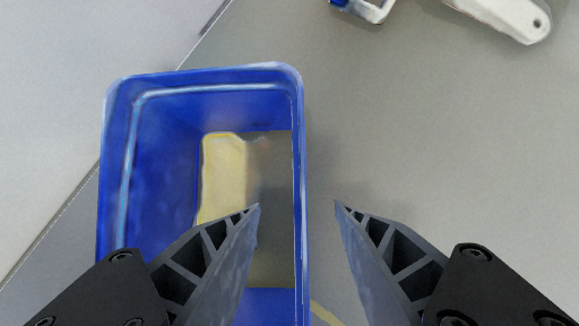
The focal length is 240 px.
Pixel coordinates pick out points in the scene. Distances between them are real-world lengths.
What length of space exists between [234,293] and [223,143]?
0.149 m

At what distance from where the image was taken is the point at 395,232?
0.078 m

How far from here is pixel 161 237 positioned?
16.0 centimetres

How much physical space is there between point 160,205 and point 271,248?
86 mm

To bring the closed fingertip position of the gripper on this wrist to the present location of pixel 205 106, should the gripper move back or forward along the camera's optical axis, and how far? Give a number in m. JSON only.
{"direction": "forward", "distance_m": 0.034}

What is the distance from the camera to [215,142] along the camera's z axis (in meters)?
0.209

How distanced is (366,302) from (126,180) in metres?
0.134

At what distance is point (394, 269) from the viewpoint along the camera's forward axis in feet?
0.263

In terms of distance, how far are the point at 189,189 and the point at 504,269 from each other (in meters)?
0.191

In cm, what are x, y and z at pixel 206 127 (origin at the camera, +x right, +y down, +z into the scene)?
(-6.7, -2.9, 19.5)

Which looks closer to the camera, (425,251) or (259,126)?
(425,251)

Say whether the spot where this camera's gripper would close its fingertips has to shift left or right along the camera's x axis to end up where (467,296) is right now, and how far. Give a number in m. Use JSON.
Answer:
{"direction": "right", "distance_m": 0.027}

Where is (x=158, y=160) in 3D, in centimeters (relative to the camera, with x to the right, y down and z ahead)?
(-8.6, -0.2, 16.1)

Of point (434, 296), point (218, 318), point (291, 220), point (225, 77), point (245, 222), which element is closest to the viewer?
point (434, 296)

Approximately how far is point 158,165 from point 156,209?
0.029m

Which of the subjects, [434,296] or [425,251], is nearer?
[434,296]

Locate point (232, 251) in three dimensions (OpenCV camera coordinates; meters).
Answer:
(-0.018, 0.027, 0.075)

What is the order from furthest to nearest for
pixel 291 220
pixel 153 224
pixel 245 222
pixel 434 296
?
1. pixel 291 220
2. pixel 153 224
3. pixel 245 222
4. pixel 434 296

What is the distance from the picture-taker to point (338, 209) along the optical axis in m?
0.108

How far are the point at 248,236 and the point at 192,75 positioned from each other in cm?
8.7

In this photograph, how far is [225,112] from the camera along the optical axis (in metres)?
0.165

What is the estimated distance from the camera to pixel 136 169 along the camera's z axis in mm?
142

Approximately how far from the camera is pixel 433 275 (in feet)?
0.205

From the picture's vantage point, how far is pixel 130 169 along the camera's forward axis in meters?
0.138

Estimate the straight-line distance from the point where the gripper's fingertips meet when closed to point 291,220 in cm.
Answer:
7.2

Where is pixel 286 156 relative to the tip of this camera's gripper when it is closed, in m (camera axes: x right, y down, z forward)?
(-0.007, -0.032, 0.077)

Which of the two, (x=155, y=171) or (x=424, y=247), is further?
(x=155, y=171)
